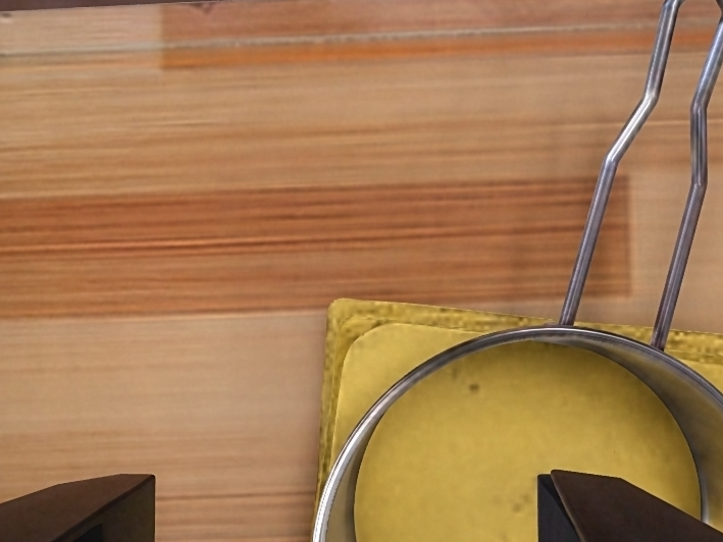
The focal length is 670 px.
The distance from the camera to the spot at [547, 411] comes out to 165 millimetres.
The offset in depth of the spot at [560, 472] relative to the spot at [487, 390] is -77 millimetres.
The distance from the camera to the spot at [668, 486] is 164 millimetres.
